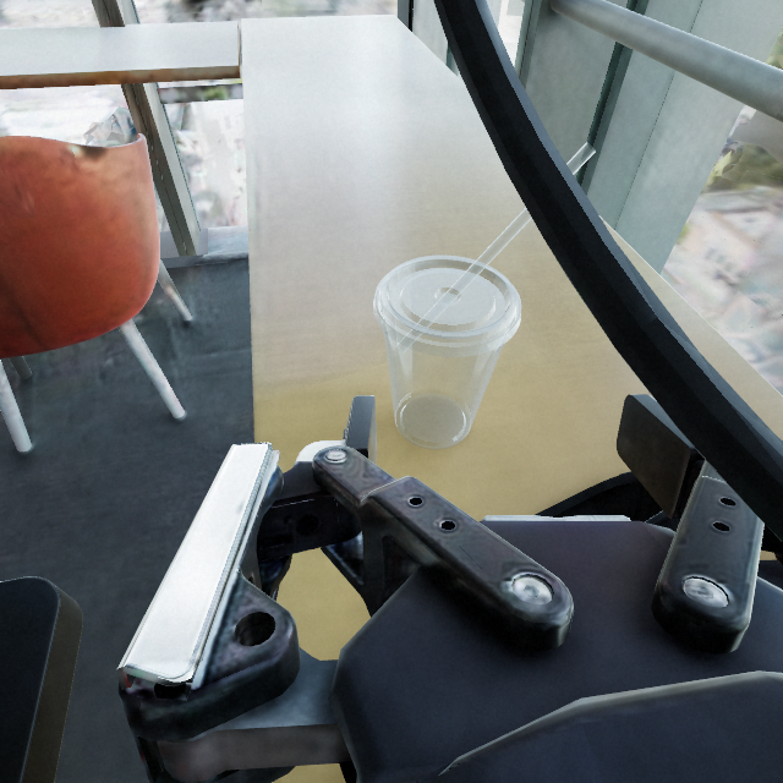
- What's the straight-line gap from fingertip to the spot at pixel (776, 571)?
- 24.5 centimetres
- The spot at pixel (772, 568) - right of the hand or not?
- yep
- Estimate the vertical offset, in the gripper's frame, from the end-effector axis to the spot at pixel (772, 568).
- 13.9 centimetres down
- Give the depth of the spot at pixel (772, 568) relative to the camera.
- 29.0 centimetres
